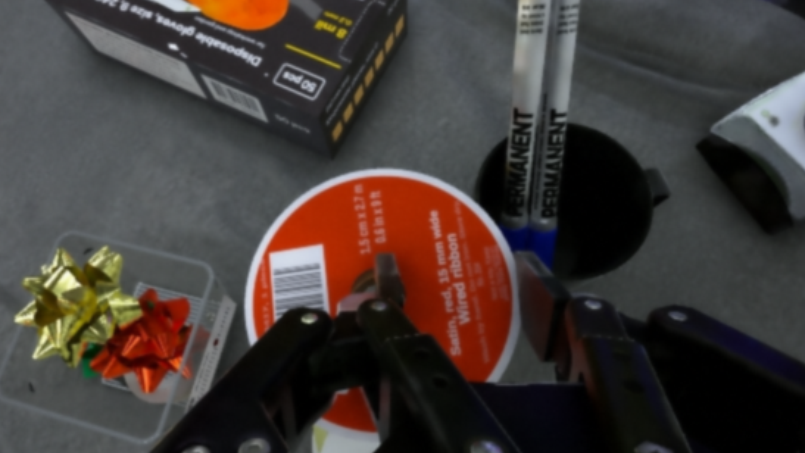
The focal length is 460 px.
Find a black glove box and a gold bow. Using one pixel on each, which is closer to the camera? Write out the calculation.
Black glove box: at (318, 31), depth ≈ 31.7 cm
Gold bow: at (68, 300), depth ≈ 23.8 cm
Compare the depths: 23.8 < 31.7
Closer: gold bow
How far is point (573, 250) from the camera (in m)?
0.288
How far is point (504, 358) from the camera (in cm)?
15.4
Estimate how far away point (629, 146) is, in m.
0.340
